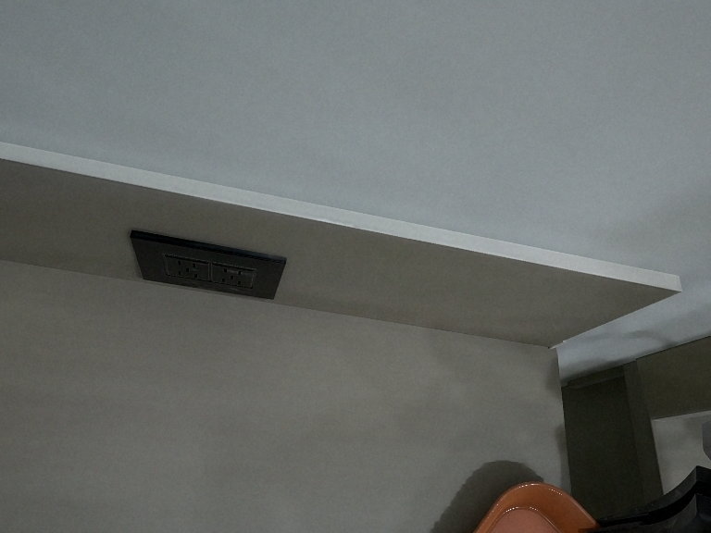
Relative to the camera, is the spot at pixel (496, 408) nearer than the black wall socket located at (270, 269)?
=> nope
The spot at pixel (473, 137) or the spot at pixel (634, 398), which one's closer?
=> the spot at pixel (473, 137)
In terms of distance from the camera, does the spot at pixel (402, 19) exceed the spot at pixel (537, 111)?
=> nope
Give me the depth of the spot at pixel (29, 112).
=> 28.8cm
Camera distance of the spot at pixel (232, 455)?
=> 44.7cm
